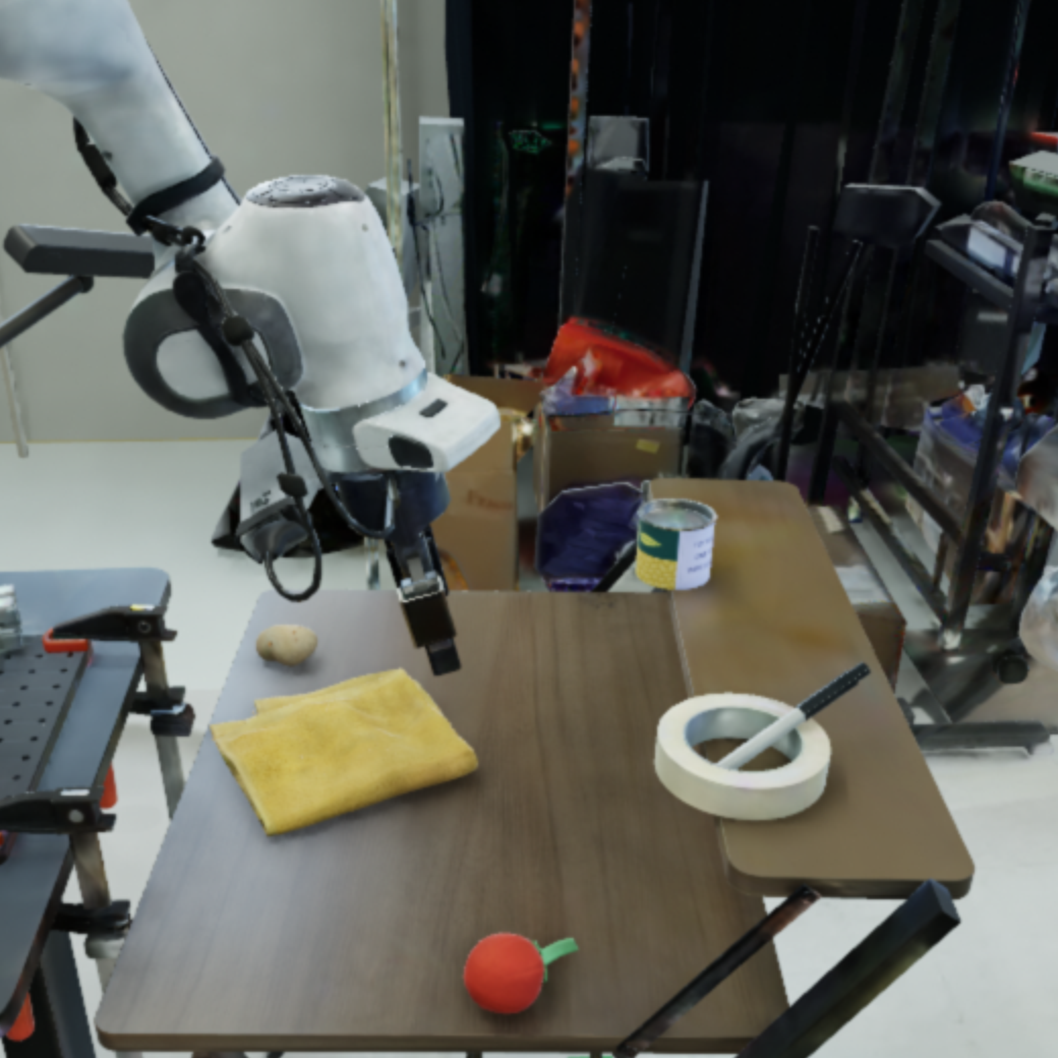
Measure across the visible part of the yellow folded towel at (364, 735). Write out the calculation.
True size ≈ 18.1 cm
Edge pixels: (234, 778), (441, 711)
Apparent size = √((441 - 234)² + (778 - 711)²) = 218 px
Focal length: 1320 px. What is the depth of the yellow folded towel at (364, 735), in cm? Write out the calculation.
Distance from the camera = focal length · true size / apparent size = 1320 · 18.1 / 218 = 109.6 cm
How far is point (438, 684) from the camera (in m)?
1.210
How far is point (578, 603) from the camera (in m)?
1.358
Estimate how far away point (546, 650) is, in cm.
127.0
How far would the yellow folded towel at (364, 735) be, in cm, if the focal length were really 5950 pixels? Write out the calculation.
Distance from the camera = focal length · true size / apparent size = 5950 · 18.1 / 218 = 494.0 cm
